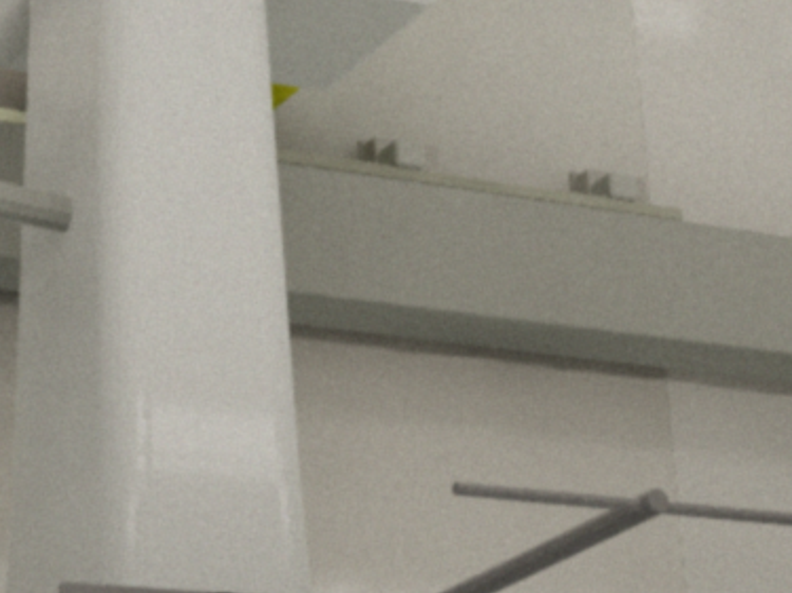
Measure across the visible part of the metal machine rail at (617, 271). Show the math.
Real size: about 15.3 cm
Edge pixels: (607, 360), (629, 175)
Size in pixels = sqrt((629 - 607)^2 + (360 - 175)^2) = 186 px
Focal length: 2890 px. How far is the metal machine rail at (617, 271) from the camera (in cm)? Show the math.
Depth = focal length * real size / size in pixels = 2890 * 15.3 / 186 = 237.7 cm
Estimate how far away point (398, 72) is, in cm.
239.1
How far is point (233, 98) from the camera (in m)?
1.853
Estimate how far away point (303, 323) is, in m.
2.242
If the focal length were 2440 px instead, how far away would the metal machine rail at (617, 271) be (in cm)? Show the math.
Depth = focal length * real size / size in pixels = 2440 * 15.3 / 186 = 200.7 cm
